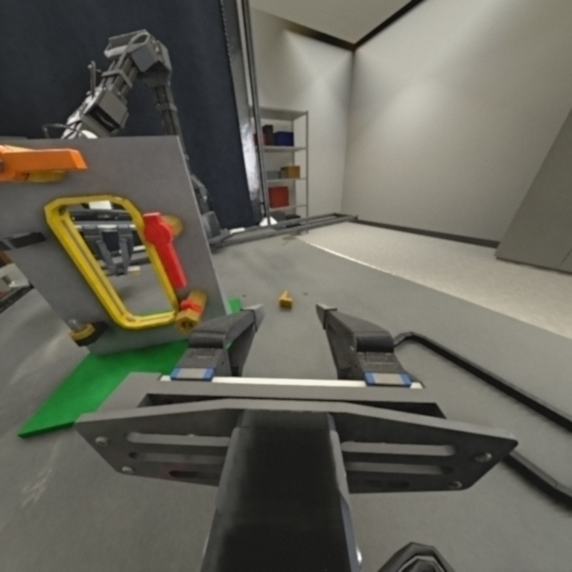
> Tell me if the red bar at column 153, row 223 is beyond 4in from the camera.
Yes.
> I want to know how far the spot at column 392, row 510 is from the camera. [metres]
0.122m.
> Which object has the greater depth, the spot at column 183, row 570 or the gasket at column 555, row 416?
The gasket at column 555, row 416.
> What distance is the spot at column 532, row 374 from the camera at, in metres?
0.195m.
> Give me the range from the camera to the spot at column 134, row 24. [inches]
19.7in.
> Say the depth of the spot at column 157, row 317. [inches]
9.4in.
